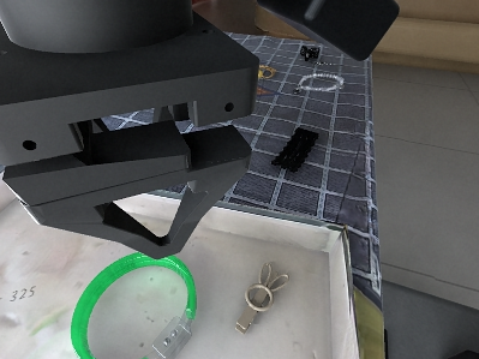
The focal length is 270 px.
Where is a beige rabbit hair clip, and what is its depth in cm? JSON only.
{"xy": [258, 300], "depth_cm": 17.8}
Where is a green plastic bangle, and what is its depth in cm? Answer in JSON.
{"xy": [173, 343], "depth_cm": 15.1}
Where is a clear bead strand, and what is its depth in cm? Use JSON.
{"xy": [341, 84], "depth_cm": 43.2}
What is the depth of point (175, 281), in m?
0.194
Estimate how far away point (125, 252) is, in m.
0.211
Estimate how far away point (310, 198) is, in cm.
26.3
